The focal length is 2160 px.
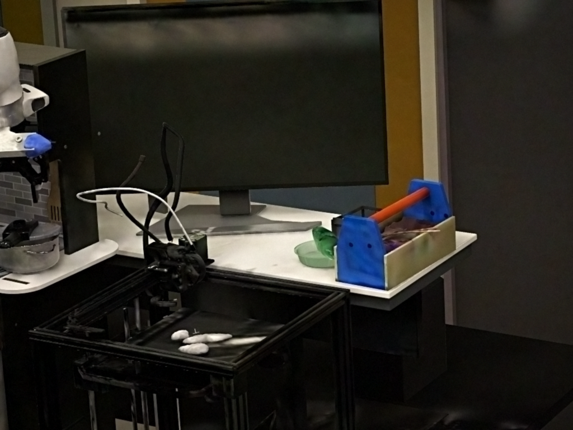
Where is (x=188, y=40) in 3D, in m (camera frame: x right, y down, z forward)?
(-0.187, -0.335, 4.139)

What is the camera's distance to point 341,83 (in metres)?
4.155

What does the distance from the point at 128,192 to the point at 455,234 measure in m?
0.666

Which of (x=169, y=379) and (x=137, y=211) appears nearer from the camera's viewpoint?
(x=169, y=379)

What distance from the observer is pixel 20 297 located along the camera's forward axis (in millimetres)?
3908

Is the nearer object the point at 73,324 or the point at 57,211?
the point at 73,324

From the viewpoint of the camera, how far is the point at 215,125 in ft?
13.770

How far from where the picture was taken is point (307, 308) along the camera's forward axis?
4.219 metres

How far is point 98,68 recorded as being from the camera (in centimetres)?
416.7

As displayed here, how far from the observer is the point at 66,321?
3.821 m

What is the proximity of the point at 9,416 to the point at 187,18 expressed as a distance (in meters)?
0.827

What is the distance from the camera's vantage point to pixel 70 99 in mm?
3943

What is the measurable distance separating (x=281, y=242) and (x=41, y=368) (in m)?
0.603

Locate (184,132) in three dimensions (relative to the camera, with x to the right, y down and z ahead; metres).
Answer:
(-0.199, -0.159, 4.205)

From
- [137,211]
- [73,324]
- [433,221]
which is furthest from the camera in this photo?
[137,211]

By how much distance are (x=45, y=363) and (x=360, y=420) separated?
0.932 meters

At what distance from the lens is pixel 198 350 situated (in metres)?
3.725
